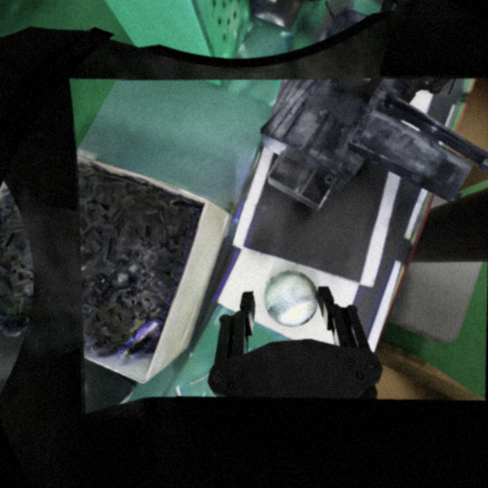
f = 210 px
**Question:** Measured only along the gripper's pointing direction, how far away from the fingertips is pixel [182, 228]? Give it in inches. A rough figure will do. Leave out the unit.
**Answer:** 1

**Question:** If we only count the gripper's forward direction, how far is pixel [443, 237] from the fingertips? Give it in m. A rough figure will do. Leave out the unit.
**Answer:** 0.22

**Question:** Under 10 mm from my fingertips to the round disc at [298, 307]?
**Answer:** no

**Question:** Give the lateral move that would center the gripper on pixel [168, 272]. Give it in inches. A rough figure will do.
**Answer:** left 4

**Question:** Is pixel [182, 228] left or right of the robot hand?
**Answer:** left

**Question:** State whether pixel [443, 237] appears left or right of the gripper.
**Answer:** right

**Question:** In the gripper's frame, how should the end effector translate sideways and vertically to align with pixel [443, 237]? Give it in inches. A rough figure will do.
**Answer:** right 13, down 2

